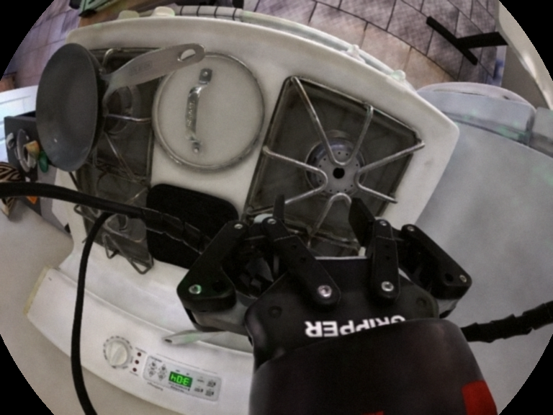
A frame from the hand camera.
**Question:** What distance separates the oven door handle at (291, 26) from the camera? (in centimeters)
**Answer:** 28.8

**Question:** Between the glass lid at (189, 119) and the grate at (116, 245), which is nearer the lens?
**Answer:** glass lid

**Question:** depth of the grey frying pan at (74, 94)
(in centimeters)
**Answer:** 19.6

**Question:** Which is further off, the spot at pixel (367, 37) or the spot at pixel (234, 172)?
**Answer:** spot at pixel (367, 37)

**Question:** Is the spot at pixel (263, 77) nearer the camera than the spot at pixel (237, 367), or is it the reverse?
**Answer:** spot at pixel (263, 77)

